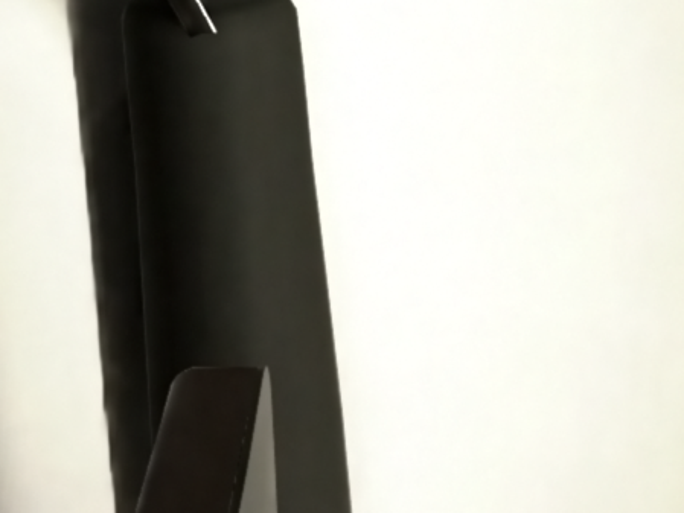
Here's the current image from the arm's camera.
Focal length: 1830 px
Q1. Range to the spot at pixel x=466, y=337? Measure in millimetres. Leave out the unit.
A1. 218

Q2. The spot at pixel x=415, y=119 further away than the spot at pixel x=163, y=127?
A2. yes

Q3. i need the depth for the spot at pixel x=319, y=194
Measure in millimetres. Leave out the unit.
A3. 203

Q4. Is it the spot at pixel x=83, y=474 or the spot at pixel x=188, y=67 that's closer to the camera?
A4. spot at pixel x=188, y=67

